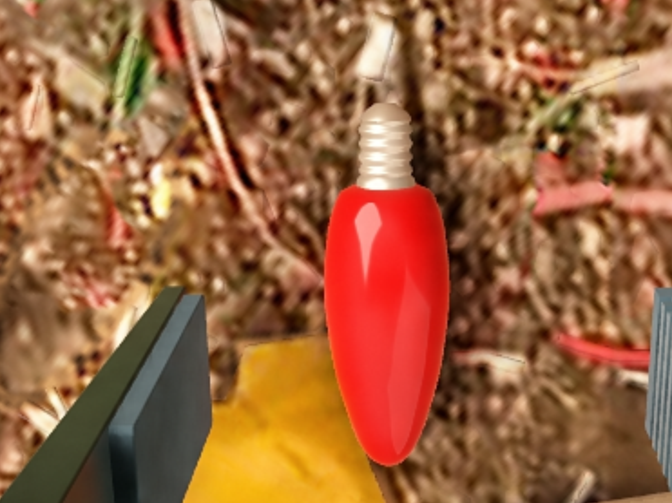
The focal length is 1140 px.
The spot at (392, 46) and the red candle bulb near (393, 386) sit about 65mm from each other.
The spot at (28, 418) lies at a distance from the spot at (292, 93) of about 90mm.
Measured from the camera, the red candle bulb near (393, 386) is 214mm away.
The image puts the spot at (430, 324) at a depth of 213mm.
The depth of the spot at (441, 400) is 241mm.
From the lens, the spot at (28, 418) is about 246mm away.
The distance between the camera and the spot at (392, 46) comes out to 218mm.
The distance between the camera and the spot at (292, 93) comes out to 222mm.
